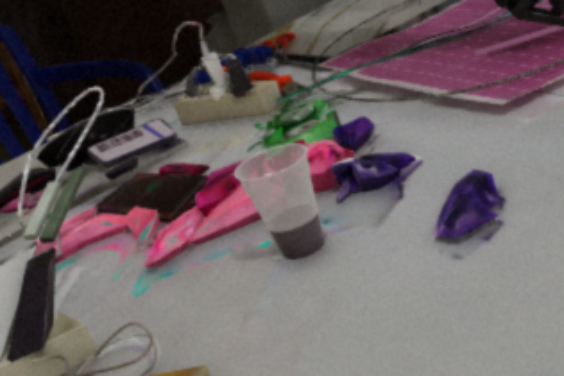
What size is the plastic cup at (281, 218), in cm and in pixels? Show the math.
Physical size ~ 11.1 cm
Edge pixels: (268, 148), (290, 259)
Size in the image = sqrt((290 - 268)**2 + (259 - 148)**2) = 113 px
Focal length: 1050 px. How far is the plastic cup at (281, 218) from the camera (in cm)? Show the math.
Depth = focal length * physical size / size in the image = 1050 * 11.1 / 113 = 103.1 cm
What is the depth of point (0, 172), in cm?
153.9
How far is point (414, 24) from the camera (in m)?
1.605
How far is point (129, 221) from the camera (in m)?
1.205
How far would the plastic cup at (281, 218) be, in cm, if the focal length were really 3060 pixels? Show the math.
Depth = focal length * physical size / size in the image = 3060 * 11.1 / 113 = 300.6 cm
